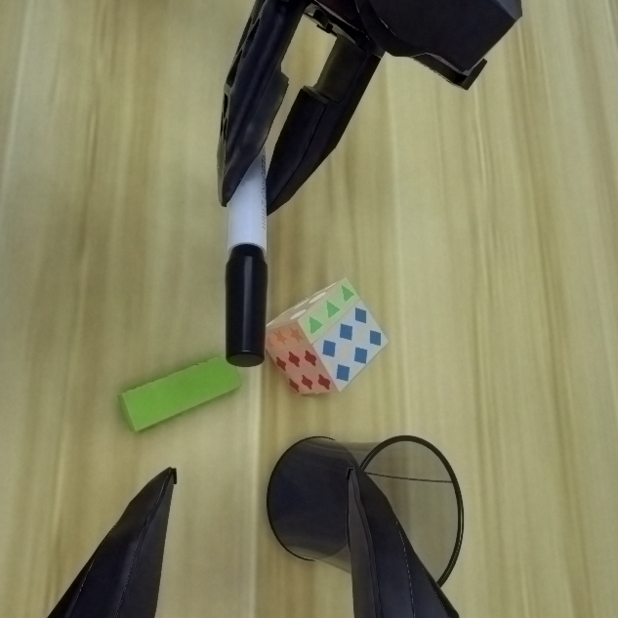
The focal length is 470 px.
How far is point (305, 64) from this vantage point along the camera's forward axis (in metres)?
0.42

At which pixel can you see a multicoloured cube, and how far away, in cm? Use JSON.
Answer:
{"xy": [330, 325], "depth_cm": 30.2}

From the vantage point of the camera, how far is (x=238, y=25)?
1.262 feet

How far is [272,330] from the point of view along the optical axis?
1.029 ft

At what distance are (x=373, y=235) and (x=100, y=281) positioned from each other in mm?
235

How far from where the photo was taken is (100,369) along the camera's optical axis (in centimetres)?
27.1

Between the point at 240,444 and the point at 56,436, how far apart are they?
11.2 centimetres

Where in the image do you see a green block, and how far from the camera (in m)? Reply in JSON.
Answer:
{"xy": [147, 413], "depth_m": 0.267}

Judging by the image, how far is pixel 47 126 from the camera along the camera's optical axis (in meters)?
0.28

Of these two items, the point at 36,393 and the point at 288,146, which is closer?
the point at 288,146

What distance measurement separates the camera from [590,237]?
25.28 inches

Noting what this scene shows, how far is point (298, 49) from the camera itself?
16.40 inches

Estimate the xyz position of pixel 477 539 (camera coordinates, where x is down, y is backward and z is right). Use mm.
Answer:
(202, -413, 147)

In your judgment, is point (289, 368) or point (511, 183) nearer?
point (289, 368)

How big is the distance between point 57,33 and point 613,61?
87.6cm

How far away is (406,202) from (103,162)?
27.3cm

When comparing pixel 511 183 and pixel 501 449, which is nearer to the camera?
pixel 501 449

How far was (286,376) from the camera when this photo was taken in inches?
13.16

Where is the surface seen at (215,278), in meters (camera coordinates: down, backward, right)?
(-0.021, -0.325, -0.066)
